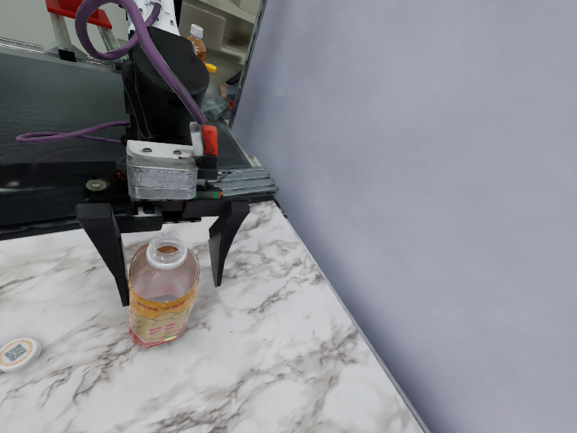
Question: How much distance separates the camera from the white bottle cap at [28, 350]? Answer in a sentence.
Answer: The white bottle cap at [28, 350] appears at a camera distance of 23.7 centimetres.

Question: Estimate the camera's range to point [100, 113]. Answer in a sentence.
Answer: Point [100, 113] appears at a camera distance of 51.8 centimetres.

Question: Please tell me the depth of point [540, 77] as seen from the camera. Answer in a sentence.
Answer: Relative to the camera, point [540, 77] sits at a depth of 24.3 centimetres.

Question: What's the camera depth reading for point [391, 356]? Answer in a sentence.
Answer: In camera coordinates, point [391, 356] has a depth of 44.2 centimetres.

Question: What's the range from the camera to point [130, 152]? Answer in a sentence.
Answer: Along the camera's viewing axis, point [130, 152] is 14.6 centimetres out.

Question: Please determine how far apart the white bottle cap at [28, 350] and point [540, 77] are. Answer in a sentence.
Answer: The actual distance between the white bottle cap at [28, 350] and point [540, 77] is close to 62.3 centimetres.

